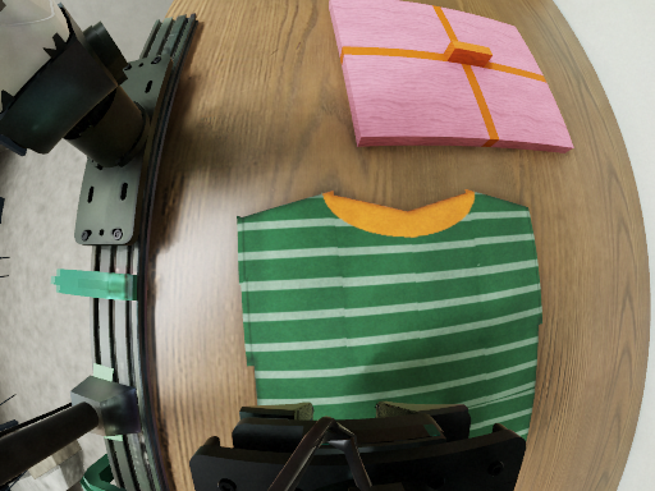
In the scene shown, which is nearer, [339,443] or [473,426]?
[339,443]

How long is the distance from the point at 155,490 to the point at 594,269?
58.6 cm

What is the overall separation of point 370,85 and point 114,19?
838 millimetres

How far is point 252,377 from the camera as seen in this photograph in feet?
0.784

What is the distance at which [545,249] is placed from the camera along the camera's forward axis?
285mm

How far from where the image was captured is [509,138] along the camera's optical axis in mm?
280

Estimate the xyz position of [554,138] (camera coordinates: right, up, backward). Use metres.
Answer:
(0.292, 0.137, -0.290)

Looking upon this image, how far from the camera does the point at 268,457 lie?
68 mm

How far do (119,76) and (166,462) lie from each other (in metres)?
0.343

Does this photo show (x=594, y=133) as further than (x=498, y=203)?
Yes

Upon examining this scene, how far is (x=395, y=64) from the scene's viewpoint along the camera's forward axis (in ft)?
0.919

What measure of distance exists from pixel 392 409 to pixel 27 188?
5.758ft

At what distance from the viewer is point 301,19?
1.004 ft

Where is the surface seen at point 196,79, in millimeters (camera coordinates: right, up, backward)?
(-148, 187, -280)

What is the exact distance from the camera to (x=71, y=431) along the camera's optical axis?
0.130 meters

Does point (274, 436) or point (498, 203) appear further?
point (498, 203)

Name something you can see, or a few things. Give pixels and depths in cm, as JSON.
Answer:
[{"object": "lid", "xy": [462, 85], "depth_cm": 28.5}]

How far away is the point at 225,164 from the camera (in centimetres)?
26.7
